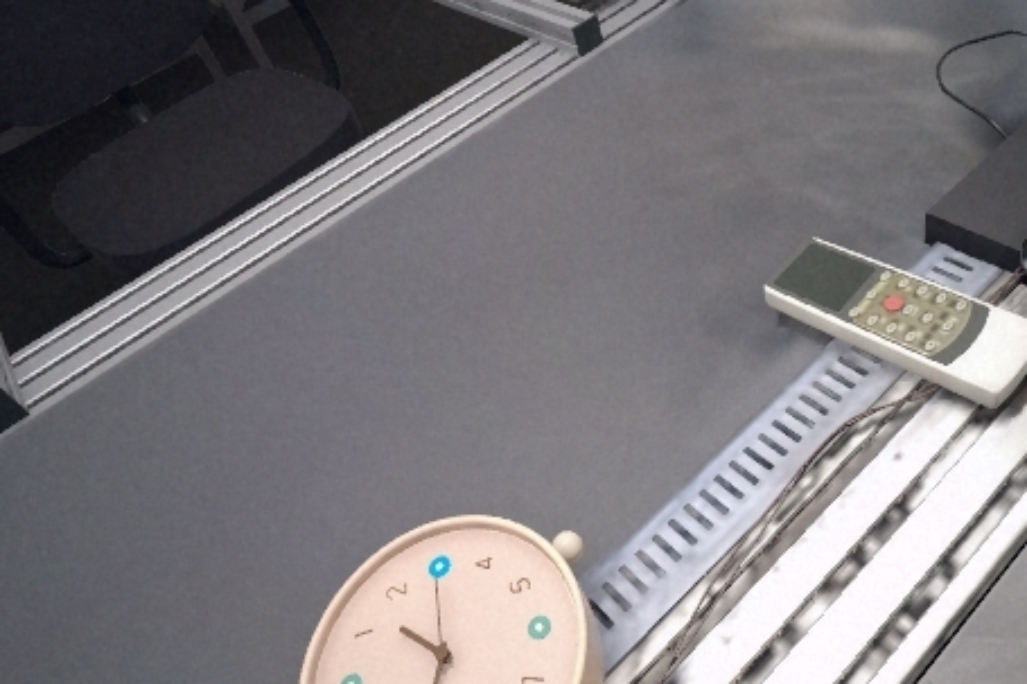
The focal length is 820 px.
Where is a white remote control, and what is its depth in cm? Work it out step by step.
Pixel: (949, 337)
Opposite edges: (777, 271), (1026, 370)
Span in pixels = sqrt((1026 - 777)**2 + (370 - 271)**2) = 268 px
True span ~ 13.8 cm
Distance = focal length * true span / span in pixels = 820 * 13.8 / 268 = 42.2 cm
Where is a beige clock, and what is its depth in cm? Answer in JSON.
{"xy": [479, 644], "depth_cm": 33.8}
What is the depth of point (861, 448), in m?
0.413
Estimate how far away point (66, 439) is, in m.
0.552
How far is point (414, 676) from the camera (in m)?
0.335
